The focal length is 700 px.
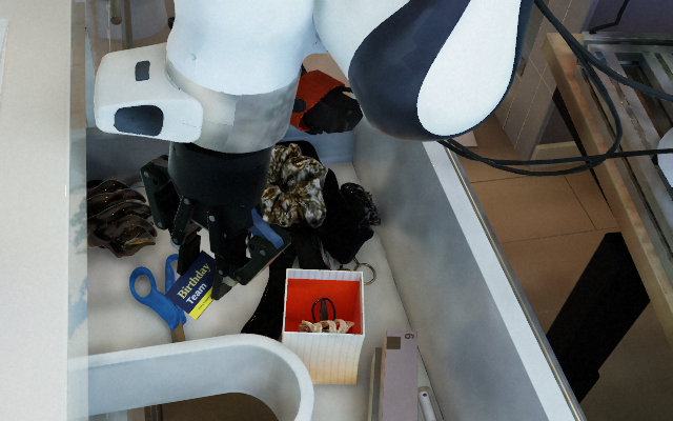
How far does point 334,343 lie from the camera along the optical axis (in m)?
0.630

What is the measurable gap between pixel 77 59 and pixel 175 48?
0.694 ft

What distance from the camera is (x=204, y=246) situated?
78.1cm

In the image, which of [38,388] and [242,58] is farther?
[242,58]

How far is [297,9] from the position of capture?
1.352ft

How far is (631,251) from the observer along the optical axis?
715 mm

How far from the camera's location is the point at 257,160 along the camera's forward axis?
19.38 inches

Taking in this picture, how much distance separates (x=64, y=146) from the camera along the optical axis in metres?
0.498

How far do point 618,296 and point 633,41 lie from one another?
0.315m

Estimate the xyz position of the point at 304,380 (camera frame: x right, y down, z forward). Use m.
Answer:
(-0.028, 0.146, 0.607)

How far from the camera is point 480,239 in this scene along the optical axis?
57.7 centimetres

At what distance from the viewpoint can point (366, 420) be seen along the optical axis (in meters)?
0.664

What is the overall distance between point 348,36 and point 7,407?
27.3cm

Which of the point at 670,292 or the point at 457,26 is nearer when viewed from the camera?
the point at 457,26

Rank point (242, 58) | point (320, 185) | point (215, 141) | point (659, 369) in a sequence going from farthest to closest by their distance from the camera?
point (659, 369) > point (320, 185) > point (215, 141) > point (242, 58)

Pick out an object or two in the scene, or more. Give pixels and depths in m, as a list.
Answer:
- blue scissors (163, 303): 0.715 m
- long carton (403, 353): 0.635 m
- small dark square (195, 303): 0.608 m

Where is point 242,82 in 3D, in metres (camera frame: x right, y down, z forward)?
(-0.057, -0.078, 0.430)

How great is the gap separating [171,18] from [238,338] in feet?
0.929
